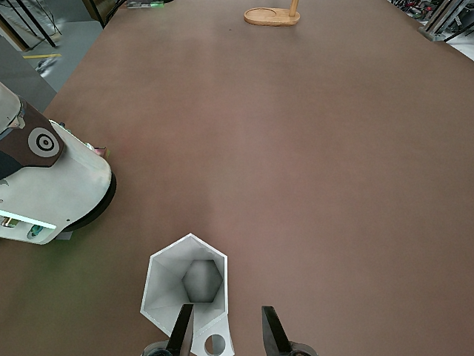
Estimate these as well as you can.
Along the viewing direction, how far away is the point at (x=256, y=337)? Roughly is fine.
approx. 9 inches
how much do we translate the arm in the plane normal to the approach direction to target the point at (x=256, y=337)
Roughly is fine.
right: 1 inch / down: 4 inches
